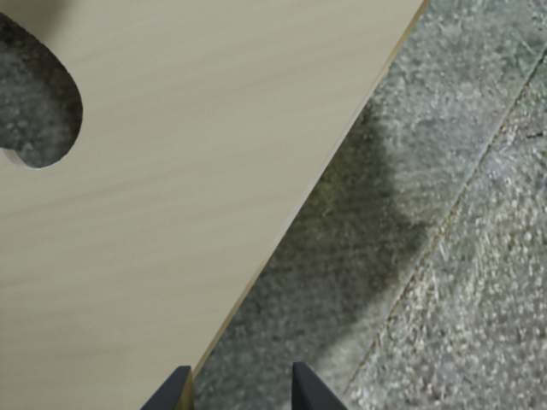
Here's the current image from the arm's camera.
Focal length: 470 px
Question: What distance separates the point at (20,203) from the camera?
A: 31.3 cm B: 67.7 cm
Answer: A

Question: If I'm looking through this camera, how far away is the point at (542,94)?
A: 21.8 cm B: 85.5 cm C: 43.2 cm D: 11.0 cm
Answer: C

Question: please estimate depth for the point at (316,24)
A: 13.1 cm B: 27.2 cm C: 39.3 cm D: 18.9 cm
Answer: B

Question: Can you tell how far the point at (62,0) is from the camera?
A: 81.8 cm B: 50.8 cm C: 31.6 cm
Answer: C

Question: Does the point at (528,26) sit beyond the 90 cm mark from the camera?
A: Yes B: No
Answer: B

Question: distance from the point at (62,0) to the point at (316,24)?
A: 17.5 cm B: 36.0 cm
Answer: A

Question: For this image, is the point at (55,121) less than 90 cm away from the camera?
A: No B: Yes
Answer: B

